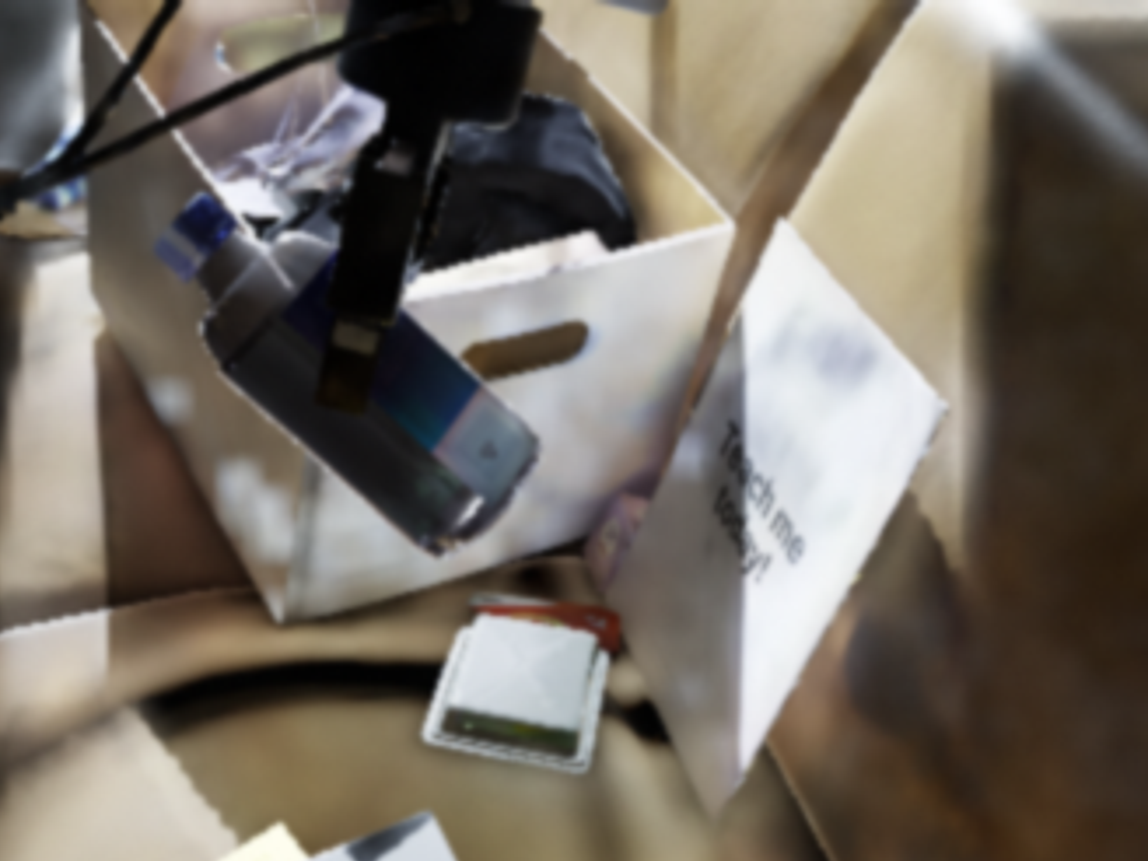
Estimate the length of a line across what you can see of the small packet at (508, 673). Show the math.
Real size ≈ 10.3 cm
Edge pixels: (448, 660), (601, 693)
Size in the image = √((601 - 448)² + (693 - 660)²) = 157 px
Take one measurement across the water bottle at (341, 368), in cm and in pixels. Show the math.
Real size ≈ 16.1 cm
Edge pixels: (213, 250), (503, 517)
Size in the image = √((503 - 213)² + (517 - 250)²) = 394 px
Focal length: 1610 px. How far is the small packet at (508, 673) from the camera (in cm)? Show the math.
Distance from the camera = focal length × real size / size in the image = 1610 × 10.3 / 157 = 105.6 cm
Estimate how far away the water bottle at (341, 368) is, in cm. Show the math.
Distance from the camera = focal length × real size / size in the image = 1610 × 16.1 / 394 = 65.8 cm
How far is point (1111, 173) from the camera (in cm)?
82.1
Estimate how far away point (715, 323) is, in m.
1.128
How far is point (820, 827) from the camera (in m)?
0.962
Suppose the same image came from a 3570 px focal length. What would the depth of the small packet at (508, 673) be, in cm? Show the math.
Distance from the camera = focal length × real size / size in the image = 3570 × 10.3 / 157 = 234.2 cm
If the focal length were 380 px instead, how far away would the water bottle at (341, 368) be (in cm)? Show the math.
Distance from the camera = focal length × real size / size in the image = 380 × 16.1 / 394 = 15.5 cm
